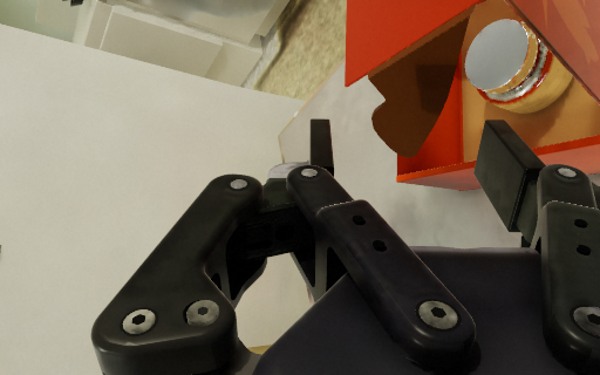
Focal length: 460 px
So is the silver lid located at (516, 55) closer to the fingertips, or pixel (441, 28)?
pixel (441, 28)
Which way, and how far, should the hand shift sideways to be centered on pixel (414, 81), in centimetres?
right by 0.8
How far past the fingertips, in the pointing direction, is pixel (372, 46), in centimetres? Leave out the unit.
5.2
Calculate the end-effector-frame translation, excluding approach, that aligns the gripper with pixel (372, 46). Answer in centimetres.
left by 0.7, then up by 2.1
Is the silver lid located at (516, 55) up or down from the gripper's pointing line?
down
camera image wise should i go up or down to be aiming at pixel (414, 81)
up
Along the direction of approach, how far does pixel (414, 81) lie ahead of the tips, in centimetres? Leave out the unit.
2.8
